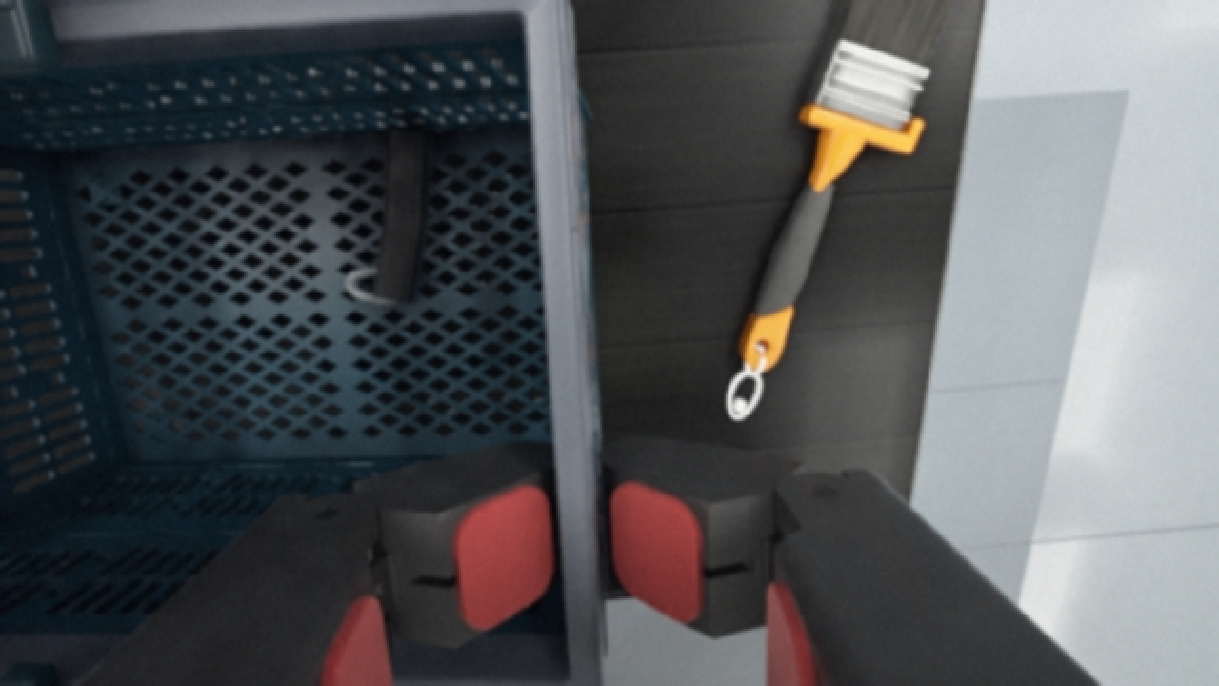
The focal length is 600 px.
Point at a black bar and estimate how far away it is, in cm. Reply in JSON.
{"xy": [406, 201], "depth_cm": 27.9}
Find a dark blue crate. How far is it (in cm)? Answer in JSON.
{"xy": [151, 536], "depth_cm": 25.9}
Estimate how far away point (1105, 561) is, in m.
1.359
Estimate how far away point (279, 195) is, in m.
0.298
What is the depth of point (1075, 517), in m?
1.307
